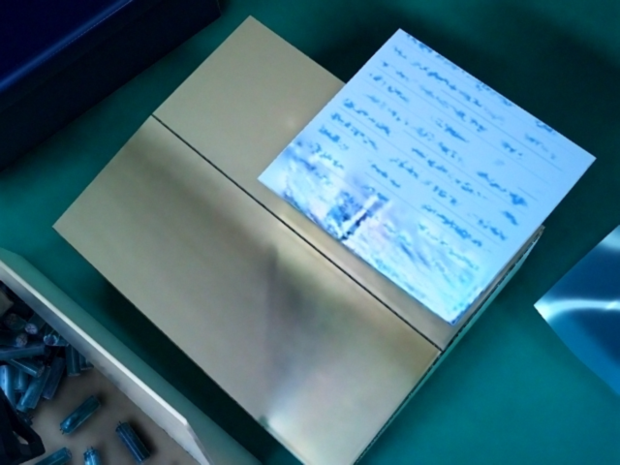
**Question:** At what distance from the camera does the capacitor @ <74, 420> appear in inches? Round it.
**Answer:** about 28 inches

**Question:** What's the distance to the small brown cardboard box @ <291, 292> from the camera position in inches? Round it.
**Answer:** about 24 inches

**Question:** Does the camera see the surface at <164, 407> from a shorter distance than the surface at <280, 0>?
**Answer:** yes

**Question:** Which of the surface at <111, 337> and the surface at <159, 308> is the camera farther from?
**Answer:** the surface at <111, 337>

